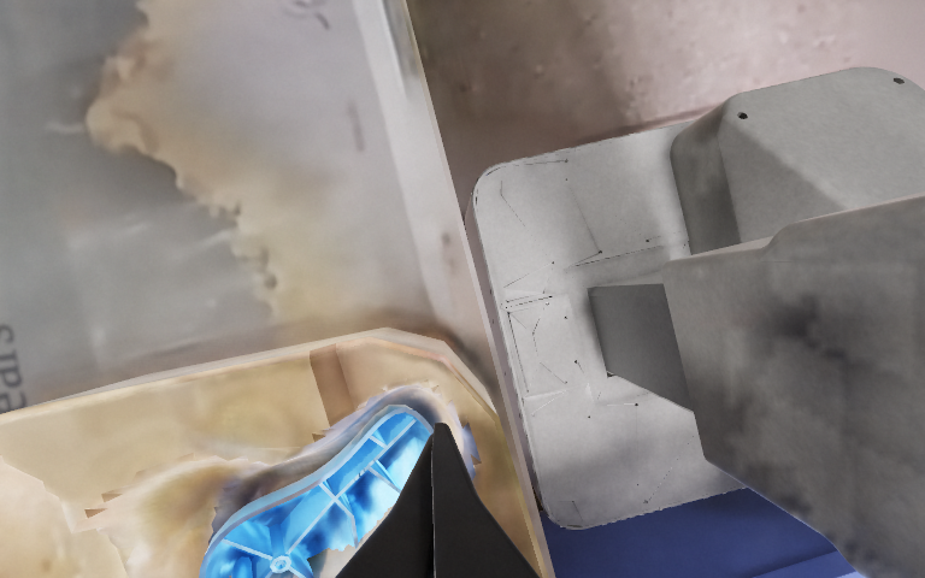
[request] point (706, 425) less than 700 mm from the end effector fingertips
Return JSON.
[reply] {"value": true}
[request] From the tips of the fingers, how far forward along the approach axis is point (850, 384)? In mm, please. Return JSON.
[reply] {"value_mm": 77}
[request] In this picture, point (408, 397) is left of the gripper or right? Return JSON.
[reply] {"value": "left"}
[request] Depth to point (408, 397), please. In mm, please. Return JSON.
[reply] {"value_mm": 135}
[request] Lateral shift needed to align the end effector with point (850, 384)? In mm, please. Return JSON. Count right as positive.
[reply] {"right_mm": 183}
